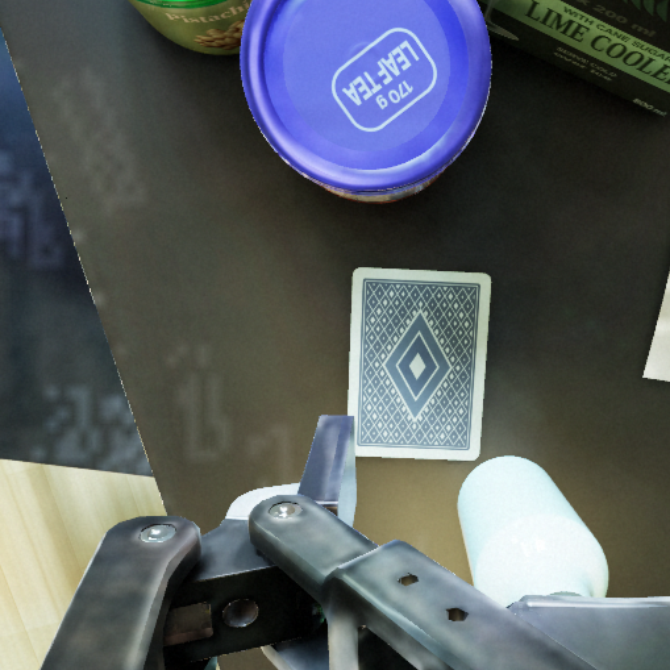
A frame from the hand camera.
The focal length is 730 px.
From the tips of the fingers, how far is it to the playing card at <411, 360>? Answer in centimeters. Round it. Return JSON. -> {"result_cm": 17}
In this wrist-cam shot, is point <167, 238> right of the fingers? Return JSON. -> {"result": false}
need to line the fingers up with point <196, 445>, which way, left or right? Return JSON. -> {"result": "left"}
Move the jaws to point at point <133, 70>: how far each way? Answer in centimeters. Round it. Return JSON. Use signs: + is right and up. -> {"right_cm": -15, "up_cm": 8}
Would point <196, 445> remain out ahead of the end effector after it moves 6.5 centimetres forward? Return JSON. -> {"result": true}
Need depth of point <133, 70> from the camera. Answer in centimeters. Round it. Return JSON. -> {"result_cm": 32}
